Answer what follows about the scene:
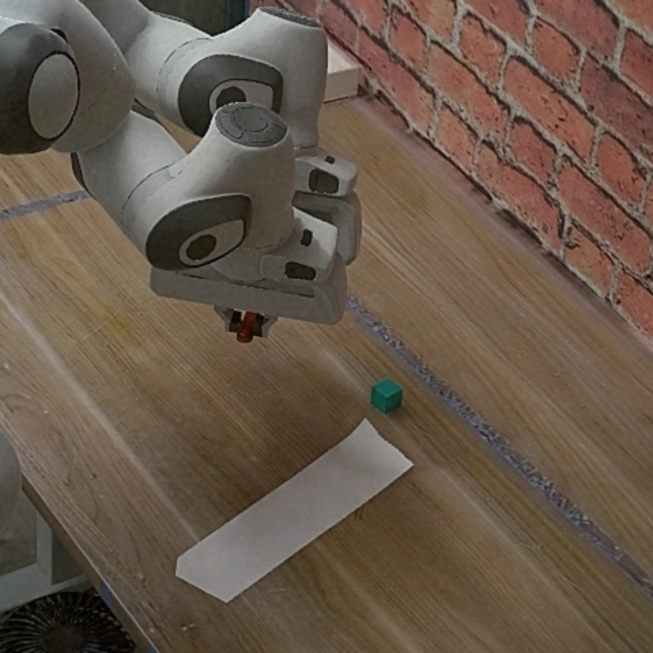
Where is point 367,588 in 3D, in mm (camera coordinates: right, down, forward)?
(41, 262, 2332)

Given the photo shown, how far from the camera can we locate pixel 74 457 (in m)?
2.460

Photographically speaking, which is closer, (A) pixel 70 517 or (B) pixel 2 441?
(B) pixel 2 441

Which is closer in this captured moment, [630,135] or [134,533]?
[134,533]

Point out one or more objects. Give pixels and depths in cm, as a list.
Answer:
- white paper strip (355, 465): 247.9 cm
- teal block (392, 395): 254.7 cm

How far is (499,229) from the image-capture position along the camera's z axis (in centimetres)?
287.2

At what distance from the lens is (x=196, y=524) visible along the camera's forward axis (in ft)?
7.840

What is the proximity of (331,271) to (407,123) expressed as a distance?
762 mm

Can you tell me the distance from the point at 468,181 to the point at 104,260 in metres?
0.498

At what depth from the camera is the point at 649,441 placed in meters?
2.556

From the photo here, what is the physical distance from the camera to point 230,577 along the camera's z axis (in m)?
2.328

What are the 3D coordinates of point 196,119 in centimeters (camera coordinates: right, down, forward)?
(-12.8, -20.5, 230.0)

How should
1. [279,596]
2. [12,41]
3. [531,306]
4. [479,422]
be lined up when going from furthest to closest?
[531,306] > [479,422] > [279,596] > [12,41]

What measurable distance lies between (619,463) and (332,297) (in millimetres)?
408

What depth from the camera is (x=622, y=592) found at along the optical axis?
92.75 inches

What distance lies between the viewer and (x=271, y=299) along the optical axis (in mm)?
2355

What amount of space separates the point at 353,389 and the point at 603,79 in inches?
18.01

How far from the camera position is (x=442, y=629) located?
90.28 inches
